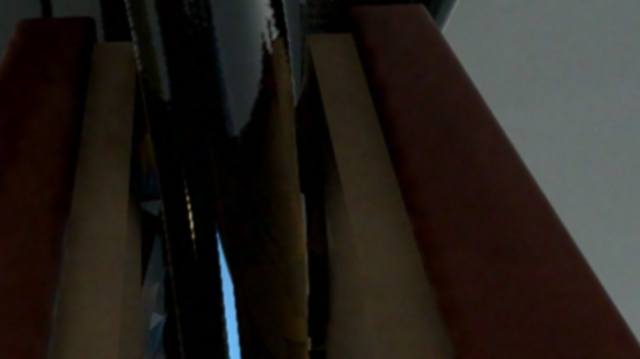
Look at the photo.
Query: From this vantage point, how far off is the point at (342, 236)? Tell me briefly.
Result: Depth: 50mm.
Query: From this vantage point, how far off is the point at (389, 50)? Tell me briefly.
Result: Depth: 61mm.
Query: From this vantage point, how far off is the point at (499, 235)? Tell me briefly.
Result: Depth: 47mm.
